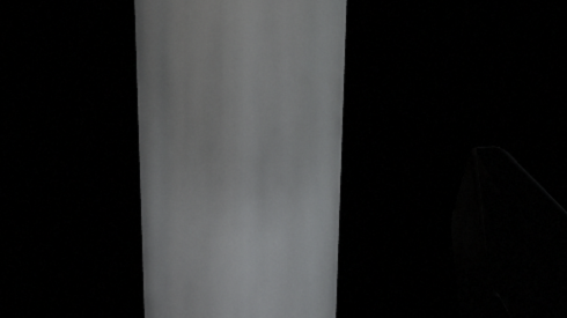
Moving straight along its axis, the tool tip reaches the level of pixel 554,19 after 6.0 cm.
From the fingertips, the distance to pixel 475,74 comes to 8.0 cm.
